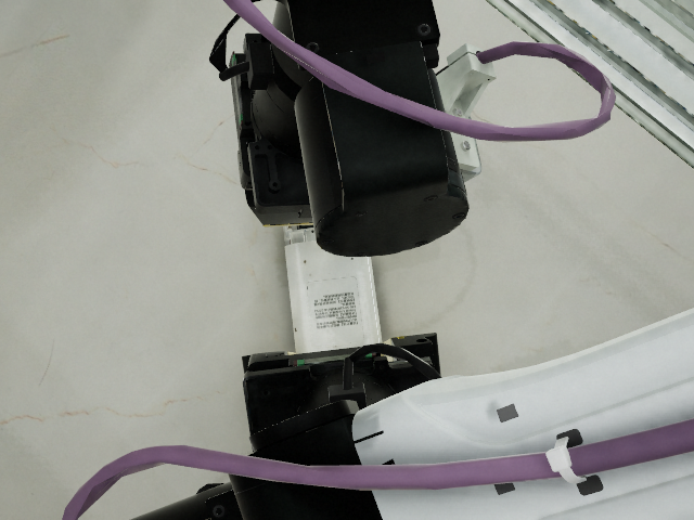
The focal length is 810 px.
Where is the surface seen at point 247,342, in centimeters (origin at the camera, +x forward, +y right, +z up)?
(51.9, -6.4, -5.3)

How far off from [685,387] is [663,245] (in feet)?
1.23

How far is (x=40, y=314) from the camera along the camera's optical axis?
52.3 centimetres

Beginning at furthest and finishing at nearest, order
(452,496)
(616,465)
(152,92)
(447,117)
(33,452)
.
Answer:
(152,92) > (33,452) > (447,117) > (452,496) > (616,465)

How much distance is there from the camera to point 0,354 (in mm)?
517

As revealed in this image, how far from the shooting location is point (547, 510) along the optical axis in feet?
0.66

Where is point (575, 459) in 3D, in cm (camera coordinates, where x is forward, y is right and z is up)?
(19.0, 5.4, -4.7)

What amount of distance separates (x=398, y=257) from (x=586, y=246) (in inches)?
4.88

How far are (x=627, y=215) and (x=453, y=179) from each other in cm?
29.3

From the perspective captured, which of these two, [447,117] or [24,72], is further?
[24,72]

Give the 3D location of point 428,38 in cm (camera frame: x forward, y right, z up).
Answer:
(27.6, 2.8, 7.6)

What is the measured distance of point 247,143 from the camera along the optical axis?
1.348 ft

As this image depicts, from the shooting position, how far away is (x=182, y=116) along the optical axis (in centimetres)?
55.4

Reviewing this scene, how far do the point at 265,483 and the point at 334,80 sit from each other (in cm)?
12.5

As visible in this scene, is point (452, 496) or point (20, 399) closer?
point (452, 496)

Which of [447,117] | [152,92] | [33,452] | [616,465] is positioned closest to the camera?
[616,465]

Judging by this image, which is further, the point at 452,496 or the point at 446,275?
the point at 446,275

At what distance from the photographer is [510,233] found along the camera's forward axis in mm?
536

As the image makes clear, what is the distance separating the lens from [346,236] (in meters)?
0.30

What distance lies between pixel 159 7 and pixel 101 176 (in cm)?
13.1

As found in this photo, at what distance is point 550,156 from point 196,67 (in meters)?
0.25

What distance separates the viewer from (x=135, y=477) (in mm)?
500

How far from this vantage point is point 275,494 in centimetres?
24.4
